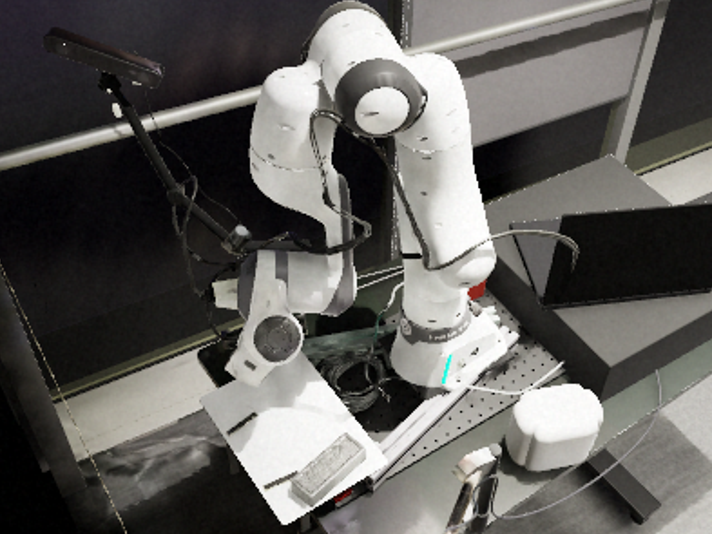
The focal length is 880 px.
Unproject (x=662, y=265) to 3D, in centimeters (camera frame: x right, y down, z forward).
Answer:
(57.0, -0.5, 158.6)

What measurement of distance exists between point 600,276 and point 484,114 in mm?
1164

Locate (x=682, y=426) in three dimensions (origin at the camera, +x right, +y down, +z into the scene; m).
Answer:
(0.961, 0.470, 2.484)

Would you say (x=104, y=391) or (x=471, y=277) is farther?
(x=104, y=391)

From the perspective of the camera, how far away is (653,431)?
247.1 centimetres

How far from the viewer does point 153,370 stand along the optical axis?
2637 mm

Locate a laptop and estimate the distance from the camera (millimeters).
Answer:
[618,257], 1555 millimeters

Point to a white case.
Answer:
[537, 426]

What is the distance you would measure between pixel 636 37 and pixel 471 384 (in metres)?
1.654

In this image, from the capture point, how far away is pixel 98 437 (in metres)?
2.469

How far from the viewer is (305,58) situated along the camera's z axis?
122.9 cm

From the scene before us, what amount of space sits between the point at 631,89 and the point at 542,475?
5.911ft

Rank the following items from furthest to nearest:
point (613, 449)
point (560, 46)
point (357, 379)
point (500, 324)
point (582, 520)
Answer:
point (560, 46) → point (613, 449) → point (582, 520) → point (500, 324) → point (357, 379)

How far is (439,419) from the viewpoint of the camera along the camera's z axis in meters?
1.570

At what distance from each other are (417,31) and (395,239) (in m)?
0.683

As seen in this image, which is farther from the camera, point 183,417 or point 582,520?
point 183,417

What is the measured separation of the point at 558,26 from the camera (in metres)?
2.561

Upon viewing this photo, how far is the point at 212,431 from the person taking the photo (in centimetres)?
248.3

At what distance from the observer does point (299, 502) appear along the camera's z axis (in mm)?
1429
